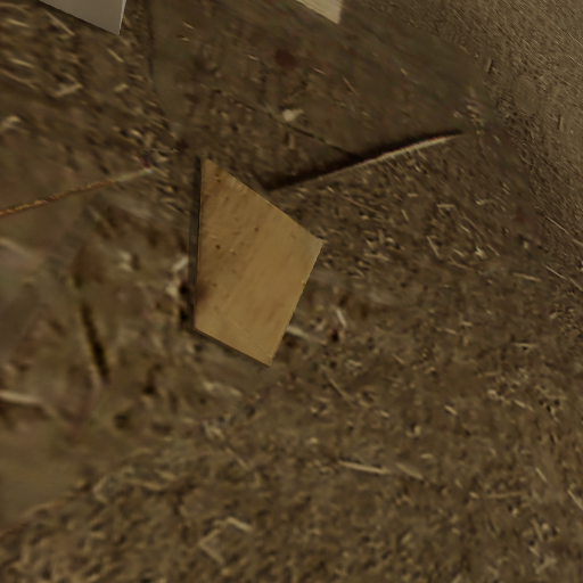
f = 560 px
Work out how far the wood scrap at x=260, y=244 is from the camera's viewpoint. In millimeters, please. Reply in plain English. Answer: The camera sees the wood scrap at x=260, y=244 at a depth of 259 mm.
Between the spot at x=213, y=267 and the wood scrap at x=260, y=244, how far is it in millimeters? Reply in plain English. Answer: From the wood scrap at x=260, y=244 to the spot at x=213, y=267 it is 29 mm.
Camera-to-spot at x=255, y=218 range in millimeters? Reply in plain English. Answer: From where the picture was taken, the spot at x=255, y=218 is about 265 mm away.
